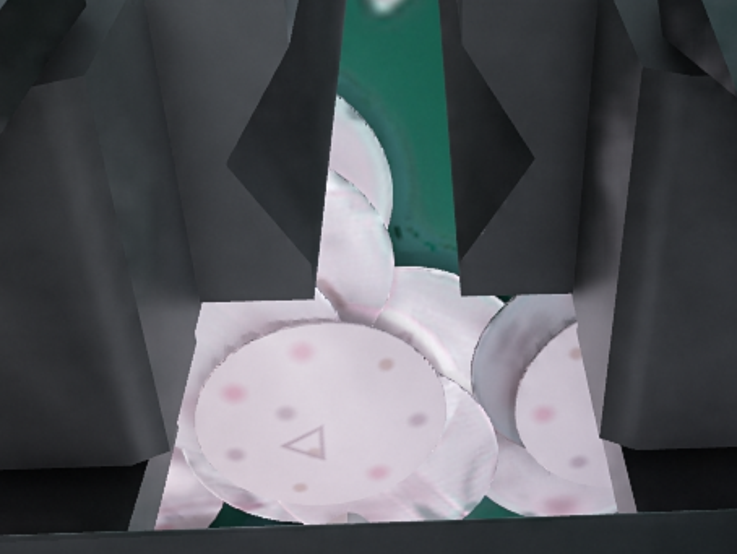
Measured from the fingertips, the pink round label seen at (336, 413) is 12 cm away.
